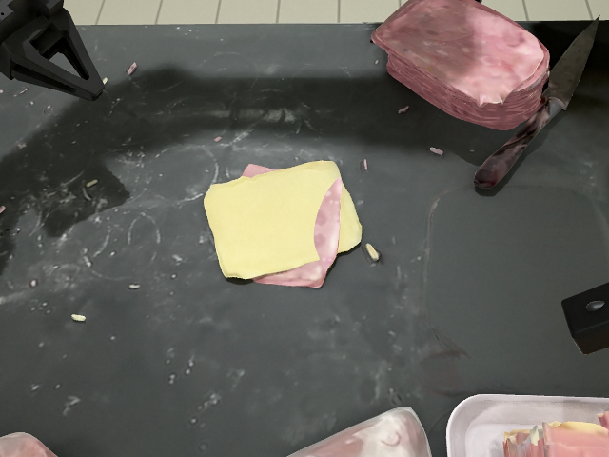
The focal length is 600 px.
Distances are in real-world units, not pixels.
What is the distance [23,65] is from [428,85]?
42.0 centimetres

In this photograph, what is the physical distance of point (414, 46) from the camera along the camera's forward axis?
64.6 cm

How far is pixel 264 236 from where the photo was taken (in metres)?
0.61

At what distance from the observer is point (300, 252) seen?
1.957 ft

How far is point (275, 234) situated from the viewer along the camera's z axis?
60.9 cm

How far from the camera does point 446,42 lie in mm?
645

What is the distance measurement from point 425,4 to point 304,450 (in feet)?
1.64

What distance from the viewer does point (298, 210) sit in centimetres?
62.3

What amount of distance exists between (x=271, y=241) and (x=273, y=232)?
10mm

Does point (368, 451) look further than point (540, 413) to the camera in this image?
No

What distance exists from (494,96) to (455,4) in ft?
0.46

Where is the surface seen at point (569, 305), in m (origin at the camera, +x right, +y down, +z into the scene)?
(0.193, 0.056, 0.433)

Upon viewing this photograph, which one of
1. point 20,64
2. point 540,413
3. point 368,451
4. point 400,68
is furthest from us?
point 400,68

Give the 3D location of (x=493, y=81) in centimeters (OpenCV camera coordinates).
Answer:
(19.4, -15.1, 61.2)

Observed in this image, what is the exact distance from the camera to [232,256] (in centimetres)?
59.9

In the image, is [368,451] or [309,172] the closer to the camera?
[368,451]

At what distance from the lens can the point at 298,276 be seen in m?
0.58
